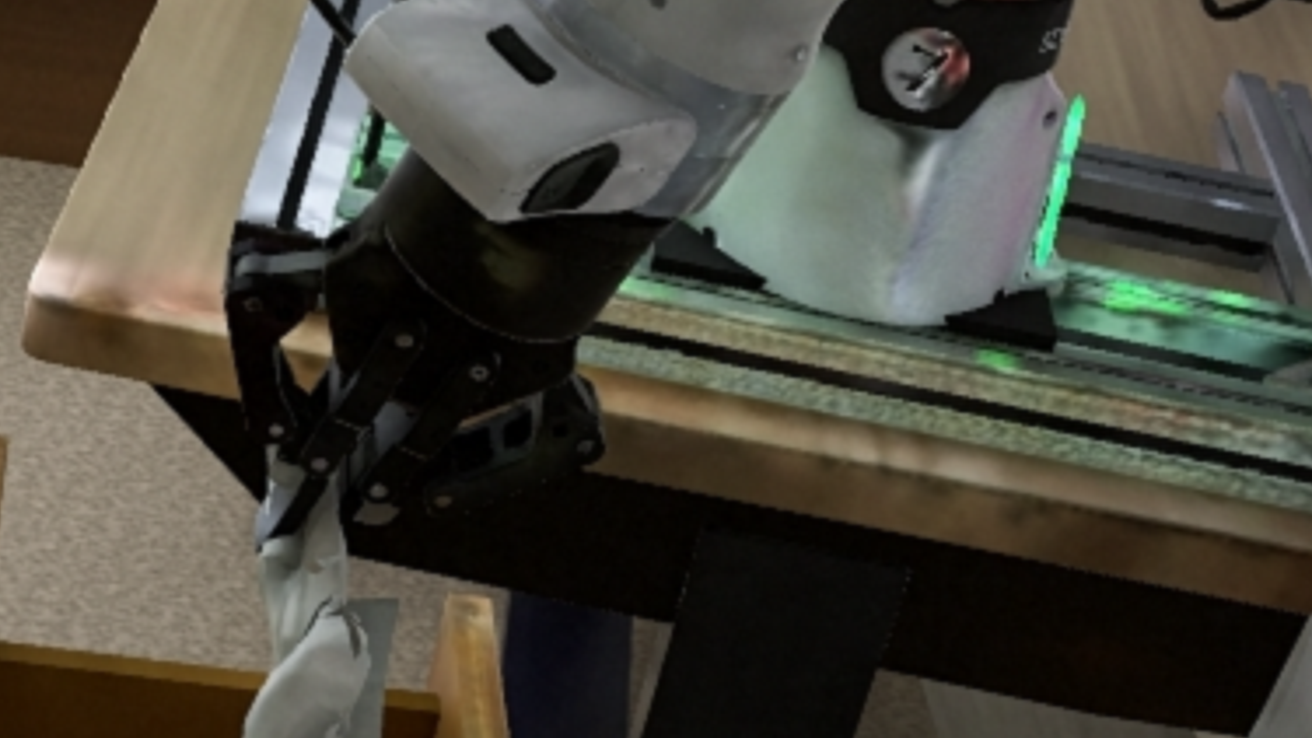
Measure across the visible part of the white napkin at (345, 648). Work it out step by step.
Actual span ≈ 3.7 cm
Edge pixels: (273, 642), (391, 653)
Span in the image = √((391 − 273)² + (653 − 642)²) = 119 px
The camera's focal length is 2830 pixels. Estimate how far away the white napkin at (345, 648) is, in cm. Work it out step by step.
Distance = focal length × actual span ÷ span in the image = 2830 × 3.7 ÷ 119 = 88.0 cm
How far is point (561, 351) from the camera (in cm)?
83.6
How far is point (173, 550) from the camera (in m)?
2.377
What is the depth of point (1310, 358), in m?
1.206
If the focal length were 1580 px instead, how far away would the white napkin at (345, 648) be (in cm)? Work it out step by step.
Distance = focal length × actual span ÷ span in the image = 1580 × 3.7 ÷ 119 = 49.1 cm
